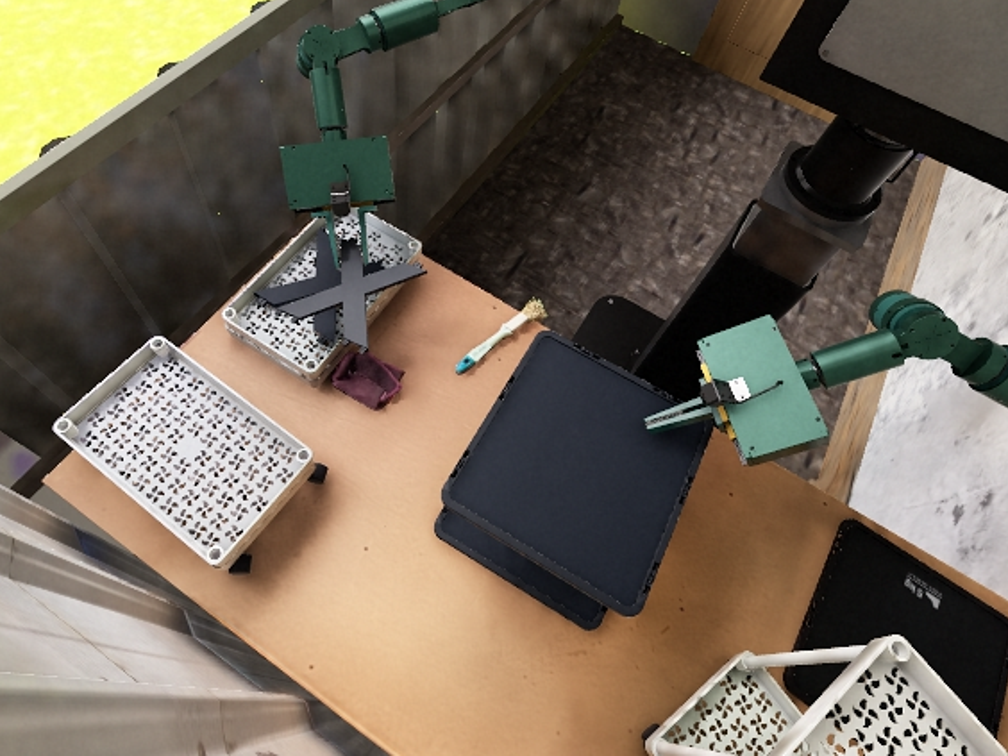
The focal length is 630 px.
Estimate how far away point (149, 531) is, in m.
0.826
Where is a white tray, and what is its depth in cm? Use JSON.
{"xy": [258, 338], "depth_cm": 91.8}
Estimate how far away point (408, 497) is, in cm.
88.1
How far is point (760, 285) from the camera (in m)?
1.006
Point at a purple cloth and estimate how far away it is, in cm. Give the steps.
Pixel: (369, 381)
Endpoints: (339, 363), (394, 394)
Size in the image = sqrt((394 - 339)**2 + (394 - 363)**2) = 63 px
Real size ~ 9.4 cm
Distance from the camera = focal length * real size / size in the image = 630 * 9.4 / 63 = 94.0 cm
